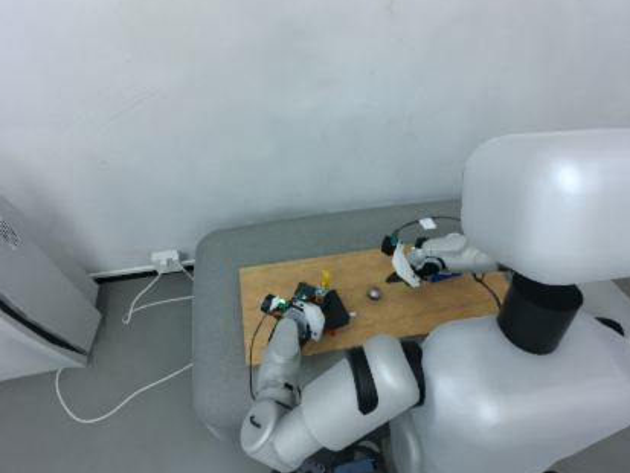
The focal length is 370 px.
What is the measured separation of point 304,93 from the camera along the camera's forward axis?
37.41 inches

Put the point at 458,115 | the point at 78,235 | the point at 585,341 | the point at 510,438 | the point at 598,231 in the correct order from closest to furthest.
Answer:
the point at 598,231 < the point at 510,438 < the point at 585,341 < the point at 458,115 < the point at 78,235

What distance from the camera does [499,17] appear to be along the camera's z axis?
89.4 centimetres

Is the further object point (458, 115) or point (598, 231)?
point (458, 115)

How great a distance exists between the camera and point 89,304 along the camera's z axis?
46.72 inches

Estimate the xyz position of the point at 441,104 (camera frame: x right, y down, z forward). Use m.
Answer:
(0.368, -0.383, 1.057)

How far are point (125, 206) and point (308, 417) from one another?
3.066 ft

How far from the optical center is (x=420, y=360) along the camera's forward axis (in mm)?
426

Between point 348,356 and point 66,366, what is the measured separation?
112.6cm

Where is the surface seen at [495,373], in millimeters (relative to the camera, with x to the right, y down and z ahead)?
(191, 144, 388)

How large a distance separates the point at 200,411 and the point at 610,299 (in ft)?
2.715

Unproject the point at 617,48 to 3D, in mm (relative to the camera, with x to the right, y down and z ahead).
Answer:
(853, -532, 1024)

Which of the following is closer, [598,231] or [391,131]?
[598,231]

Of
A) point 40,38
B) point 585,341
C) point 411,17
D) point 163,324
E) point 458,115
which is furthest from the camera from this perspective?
point 163,324

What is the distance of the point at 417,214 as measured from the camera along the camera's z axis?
117.3 centimetres

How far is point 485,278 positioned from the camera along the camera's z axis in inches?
39.09

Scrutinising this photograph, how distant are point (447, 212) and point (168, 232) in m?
0.929

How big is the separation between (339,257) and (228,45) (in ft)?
1.942

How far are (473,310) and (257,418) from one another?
63.4 centimetres

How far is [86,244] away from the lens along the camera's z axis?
47.79 inches

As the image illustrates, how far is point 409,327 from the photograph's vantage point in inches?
35.29

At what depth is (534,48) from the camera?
0.975m

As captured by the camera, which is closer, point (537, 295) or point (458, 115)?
point (537, 295)
